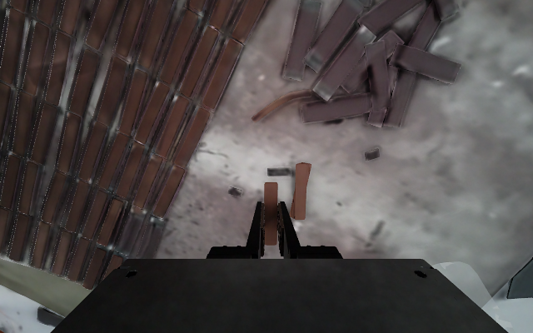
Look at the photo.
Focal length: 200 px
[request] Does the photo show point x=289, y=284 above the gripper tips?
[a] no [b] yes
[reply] [a]
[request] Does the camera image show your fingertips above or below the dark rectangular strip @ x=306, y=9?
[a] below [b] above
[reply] [a]
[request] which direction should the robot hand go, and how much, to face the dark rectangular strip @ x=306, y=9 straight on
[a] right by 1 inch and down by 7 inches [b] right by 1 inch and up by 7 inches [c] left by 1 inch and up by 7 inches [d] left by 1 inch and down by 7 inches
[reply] [b]
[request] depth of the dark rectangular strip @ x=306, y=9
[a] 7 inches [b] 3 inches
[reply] [a]
